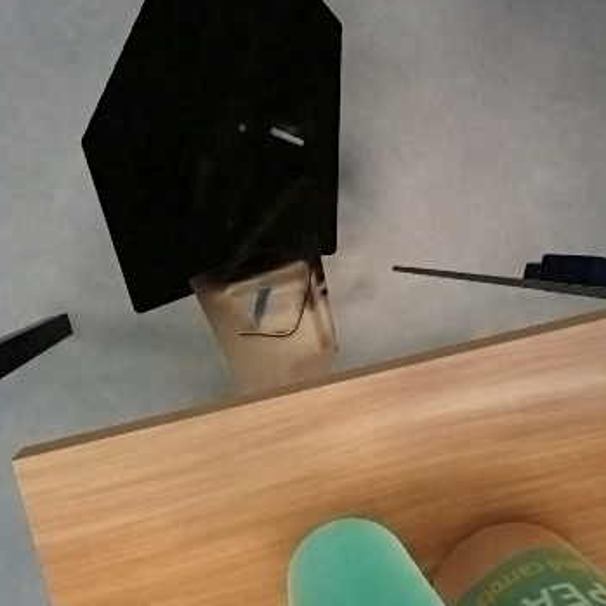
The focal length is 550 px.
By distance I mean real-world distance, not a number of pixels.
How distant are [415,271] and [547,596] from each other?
0.25 metres

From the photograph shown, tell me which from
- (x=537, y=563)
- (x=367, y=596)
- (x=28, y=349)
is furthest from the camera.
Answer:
(x=28, y=349)

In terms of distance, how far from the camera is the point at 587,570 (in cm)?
18.9

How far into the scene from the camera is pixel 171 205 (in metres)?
0.66

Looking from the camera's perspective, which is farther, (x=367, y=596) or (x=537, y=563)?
(x=537, y=563)

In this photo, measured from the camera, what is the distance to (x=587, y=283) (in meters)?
0.27

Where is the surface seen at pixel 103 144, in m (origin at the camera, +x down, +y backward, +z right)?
(-0.194, -0.640, -0.244)

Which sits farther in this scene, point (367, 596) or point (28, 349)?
point (28, 349)

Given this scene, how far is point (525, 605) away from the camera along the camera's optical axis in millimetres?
175

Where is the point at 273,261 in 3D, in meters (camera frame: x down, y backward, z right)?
(-0.056, -0.686, -0.041)

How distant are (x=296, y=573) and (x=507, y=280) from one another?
0.21m

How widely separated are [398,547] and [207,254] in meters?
0.55

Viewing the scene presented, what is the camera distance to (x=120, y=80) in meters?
0.63

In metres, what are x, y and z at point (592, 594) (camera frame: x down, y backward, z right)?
(0.086, -0.174, 0.085)

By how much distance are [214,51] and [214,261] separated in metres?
0.25

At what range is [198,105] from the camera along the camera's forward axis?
652mm

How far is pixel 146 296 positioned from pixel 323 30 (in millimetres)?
393

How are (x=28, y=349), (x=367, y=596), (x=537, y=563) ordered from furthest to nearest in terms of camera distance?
(x=28, y=349)
(x=537, y=563)
(x=367, y=596)

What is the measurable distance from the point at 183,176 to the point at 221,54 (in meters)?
0.15

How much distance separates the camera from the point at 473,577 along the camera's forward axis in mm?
196

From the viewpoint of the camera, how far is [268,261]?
26.97 inches

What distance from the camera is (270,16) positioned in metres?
0.65

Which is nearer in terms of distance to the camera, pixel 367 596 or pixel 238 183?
pixel 367 596
